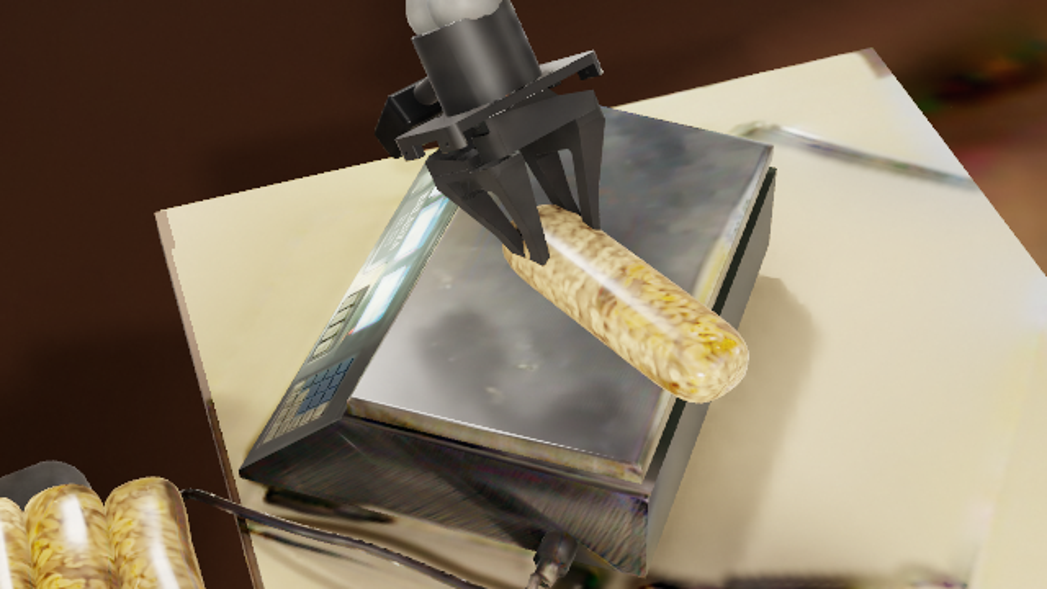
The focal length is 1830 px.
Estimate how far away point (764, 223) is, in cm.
121.6
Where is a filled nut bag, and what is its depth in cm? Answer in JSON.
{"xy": [568, 278], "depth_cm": 97.0}
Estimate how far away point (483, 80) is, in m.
0.95
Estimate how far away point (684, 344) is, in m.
0.93
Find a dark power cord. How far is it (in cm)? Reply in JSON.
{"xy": [228, 506], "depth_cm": 108.9}
